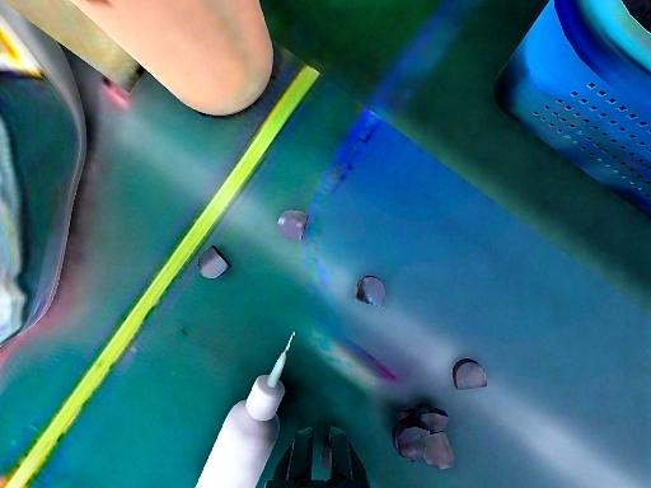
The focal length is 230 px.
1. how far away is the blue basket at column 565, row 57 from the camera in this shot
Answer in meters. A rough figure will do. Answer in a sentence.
Its depth is about 0.10 m.
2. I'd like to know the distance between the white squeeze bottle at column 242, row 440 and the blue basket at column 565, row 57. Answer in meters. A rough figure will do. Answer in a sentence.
I'd say 0.24 m.
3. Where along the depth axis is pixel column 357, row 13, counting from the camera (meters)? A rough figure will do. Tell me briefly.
Close to 0.15 m.
